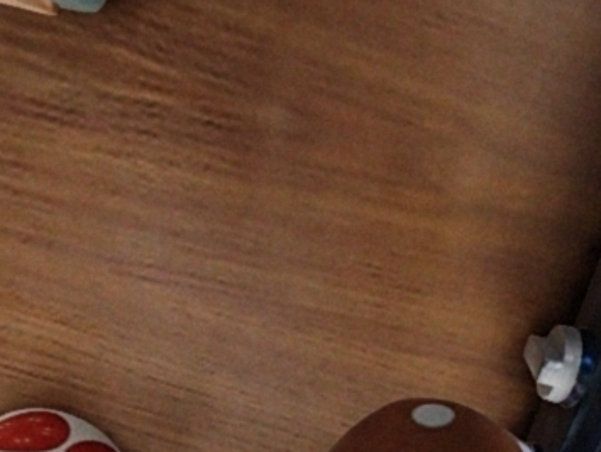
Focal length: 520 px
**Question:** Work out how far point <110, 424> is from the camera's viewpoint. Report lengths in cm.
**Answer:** Its depth is about 22.9 centimetres.

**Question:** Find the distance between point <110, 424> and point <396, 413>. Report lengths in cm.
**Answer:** They're about 17.1 centimetres apart.

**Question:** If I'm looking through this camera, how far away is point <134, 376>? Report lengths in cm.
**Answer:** Close to 22.3 centimetres.

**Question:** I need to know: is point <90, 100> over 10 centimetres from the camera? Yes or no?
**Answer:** yes

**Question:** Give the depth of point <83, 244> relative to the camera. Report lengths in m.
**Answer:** Somewhere near 0.219 metres.

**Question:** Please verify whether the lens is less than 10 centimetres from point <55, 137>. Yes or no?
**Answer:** no

